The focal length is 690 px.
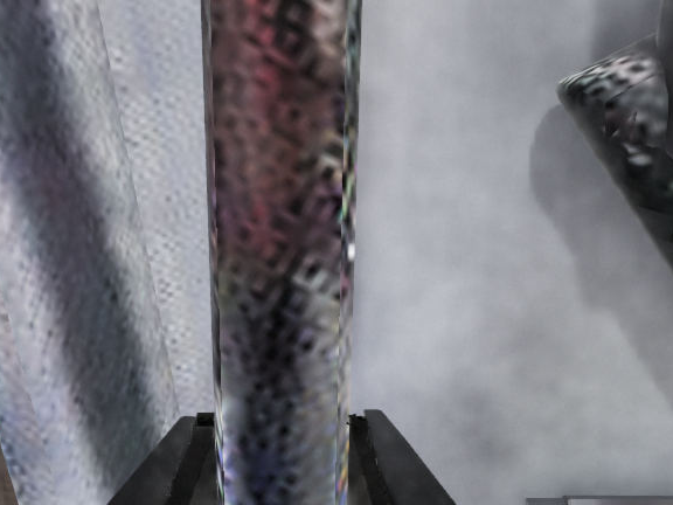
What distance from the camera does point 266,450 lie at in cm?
8.6

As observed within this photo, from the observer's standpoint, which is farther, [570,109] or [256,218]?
[570,109]

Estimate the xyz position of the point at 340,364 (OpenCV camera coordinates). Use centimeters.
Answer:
(0.0, 1.4, 8.6)

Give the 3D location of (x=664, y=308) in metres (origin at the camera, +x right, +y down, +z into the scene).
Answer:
(0.066, 0.011, 0.144)

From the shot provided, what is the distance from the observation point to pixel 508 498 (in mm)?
161

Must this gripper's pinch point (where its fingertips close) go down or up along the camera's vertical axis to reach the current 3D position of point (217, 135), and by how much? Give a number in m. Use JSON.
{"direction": "up", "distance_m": 0.041}

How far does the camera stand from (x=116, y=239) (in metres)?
0.134

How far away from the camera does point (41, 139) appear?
0.375 ft

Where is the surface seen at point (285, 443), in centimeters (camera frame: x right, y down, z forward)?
(-0.6, 2.4, 8.5)

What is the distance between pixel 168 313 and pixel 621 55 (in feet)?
0.330

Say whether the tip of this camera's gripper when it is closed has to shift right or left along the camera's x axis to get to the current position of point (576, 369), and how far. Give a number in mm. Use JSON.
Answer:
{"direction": "right", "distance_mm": 58}

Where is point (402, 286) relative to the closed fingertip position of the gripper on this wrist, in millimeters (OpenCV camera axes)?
(21, -21, 47)

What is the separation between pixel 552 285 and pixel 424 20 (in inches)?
2.31

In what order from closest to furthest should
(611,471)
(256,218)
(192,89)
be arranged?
(256,218) < (192,89) < (611,471)

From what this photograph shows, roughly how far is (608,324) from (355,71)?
9.3 centimetres

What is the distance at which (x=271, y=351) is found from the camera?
0.269ft

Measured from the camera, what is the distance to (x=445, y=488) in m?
0.161

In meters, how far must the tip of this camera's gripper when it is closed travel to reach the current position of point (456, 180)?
0.065

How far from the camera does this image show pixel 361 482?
76mm

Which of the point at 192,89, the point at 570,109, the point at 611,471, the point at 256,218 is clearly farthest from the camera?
the point at 611,471

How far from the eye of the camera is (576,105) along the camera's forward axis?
4.21 inches

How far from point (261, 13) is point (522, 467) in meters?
0.124

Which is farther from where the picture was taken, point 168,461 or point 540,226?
point 540,226

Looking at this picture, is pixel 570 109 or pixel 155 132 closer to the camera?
pixel 570 109

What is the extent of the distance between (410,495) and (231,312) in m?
0.029

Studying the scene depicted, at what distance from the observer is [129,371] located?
5.45 inches
